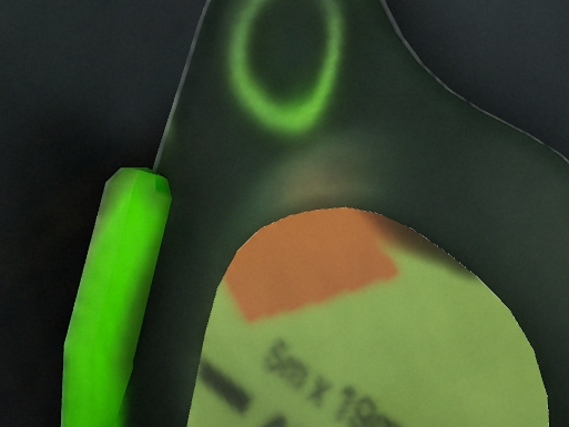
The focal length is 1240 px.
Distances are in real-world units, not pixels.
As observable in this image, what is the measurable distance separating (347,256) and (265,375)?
0.015 m

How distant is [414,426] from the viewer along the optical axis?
13.0 cm

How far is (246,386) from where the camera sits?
13.3 centimetres

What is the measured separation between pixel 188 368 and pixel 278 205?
0.020 meters

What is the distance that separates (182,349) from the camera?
13.6 centimetres

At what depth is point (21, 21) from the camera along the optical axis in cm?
18.9

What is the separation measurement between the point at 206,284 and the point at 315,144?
20 millimetres

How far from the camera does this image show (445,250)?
0.135m

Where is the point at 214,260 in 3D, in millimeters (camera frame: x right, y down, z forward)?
(-8, 5, 137)

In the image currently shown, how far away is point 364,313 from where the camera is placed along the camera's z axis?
132 millimetres

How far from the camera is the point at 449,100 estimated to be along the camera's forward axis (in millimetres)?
140

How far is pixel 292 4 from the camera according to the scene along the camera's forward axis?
0.142m

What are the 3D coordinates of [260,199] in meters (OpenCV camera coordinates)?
(-0.003, -0.002, 0.138)

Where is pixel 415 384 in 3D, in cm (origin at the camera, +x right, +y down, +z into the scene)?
(1.4, 1.8, 13.1)

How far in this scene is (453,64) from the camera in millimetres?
185

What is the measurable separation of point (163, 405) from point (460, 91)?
73 mm
